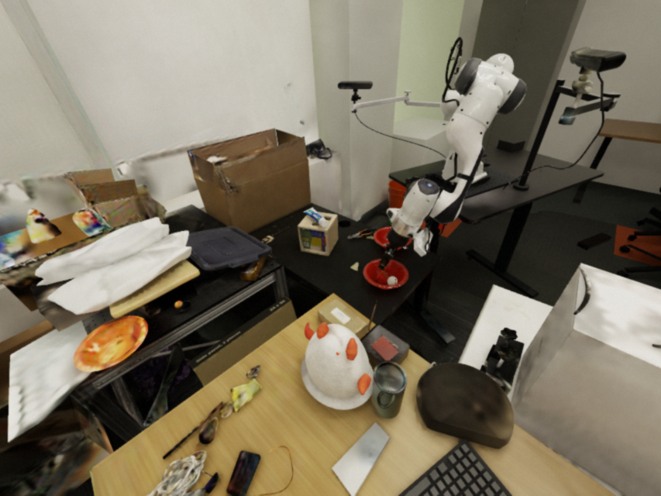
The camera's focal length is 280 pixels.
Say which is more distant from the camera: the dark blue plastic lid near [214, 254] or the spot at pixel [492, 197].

spot at pixel [492, 197]

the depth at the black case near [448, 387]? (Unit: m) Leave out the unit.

0.686

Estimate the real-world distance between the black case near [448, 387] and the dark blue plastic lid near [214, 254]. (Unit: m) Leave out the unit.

0.867

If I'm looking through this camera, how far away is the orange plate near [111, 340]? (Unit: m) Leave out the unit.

0.870

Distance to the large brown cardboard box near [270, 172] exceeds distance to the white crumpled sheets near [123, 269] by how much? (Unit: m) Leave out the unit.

0.504

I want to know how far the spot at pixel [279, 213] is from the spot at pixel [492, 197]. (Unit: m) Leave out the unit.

1.068

